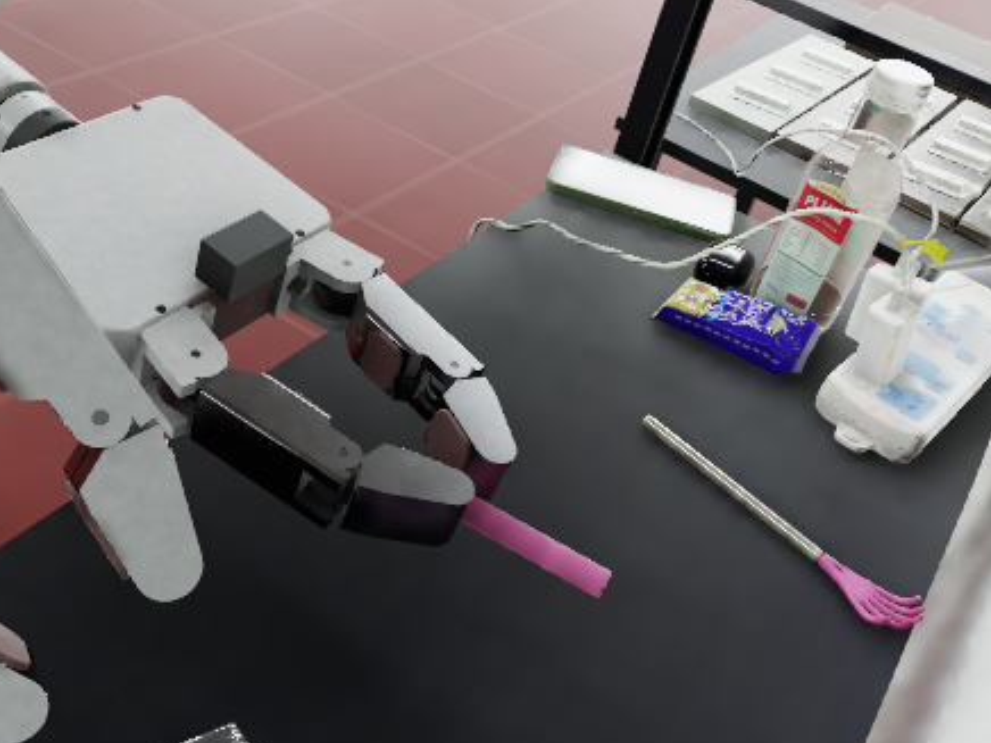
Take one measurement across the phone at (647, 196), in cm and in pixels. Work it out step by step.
Actual size: about 16.1 cm
Opposite edges: (552, 167), (733, 222)
Size in pixels = sqrt((733 - 552)^2 + (222 - 167)^2) = 189 px
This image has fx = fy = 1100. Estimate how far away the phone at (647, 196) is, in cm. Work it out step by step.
Distance from the camera = focal length * actual size / size in pixels = 1100 * 16.1 / 189 = 93.7 cm
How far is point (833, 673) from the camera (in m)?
0.599
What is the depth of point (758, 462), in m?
0.720
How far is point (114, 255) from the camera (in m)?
0.511
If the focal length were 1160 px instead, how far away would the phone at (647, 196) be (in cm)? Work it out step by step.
Distance from the camera = focal length * actual size / size in pixels = 1160 * 16.1 / 189 = 98.8 cm
